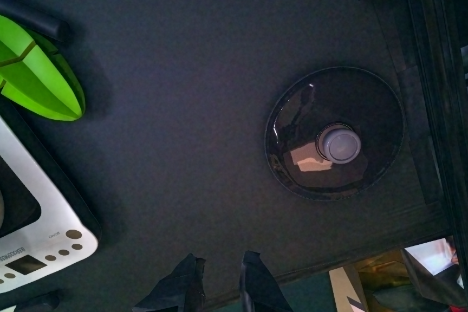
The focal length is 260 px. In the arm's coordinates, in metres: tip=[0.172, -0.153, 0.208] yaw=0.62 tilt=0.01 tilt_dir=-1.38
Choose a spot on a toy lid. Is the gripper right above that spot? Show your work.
Toy lid: at (311, 140)
Spot straight below the gripper: (232, 153)
Gap right in the picture ≈ 0.063 m
Gap up in the picture ≈ 0.016 m
Picture right, in the arm's axes = (cos(yaw), sin(yaw)) = (cos(0.62), sin(0.62)) = (0.814, 0.581)
Picture up, in the arm's axes = (-sin(yaw), cos(yaw)) = (-0.581, 0.814)
Move = gap right · picture right + gap up · picture up = 0.063 · (0.814, 0.581) + 0.016 · (-0.581, 0.814) = (0.042, 0.050) m
Target = tip + move = (0.172, -0.153) + (0.042, 0.050) = (0.214, -0.103) m
Distance to move = √(0.042² + 0.050²) = 0.065 m
Lined up (within 0.02 m)? 0.065 ≥ 0.02, so no
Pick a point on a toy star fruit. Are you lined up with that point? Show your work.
Toy star fruit: at (38, 81)
Spot straight below the gripper: (232, 153)
Gap right in the picture ≈ -0.134 m
Gap up in the picture ≈ 0.062 m
Picture right, in the arm's axes = (cos(yaw), sin(yaw)) = (cos(0.62), sin(0.62)) = (0.814, 0.581)
Picture up, in the arm's axes = (-sin(yaw), cos(yaw)) = (-0.581, 0.814)
Move = gap right · picture right + gap up · picture up = -0.134 · (0.814, 0.581) + 0.062 · (-0.581, 0.814) = (-0.145, -0.027) m
Target = tip + move = (0.172, -0.153) + (-0.145, -0.027) = (0.027, -0.180) m
Distance to move = √((-0.145)² + (-0.027)²) = 0.147 m
Lined up (within 0.02 m)? 0.147 ≥ 0.02, so no
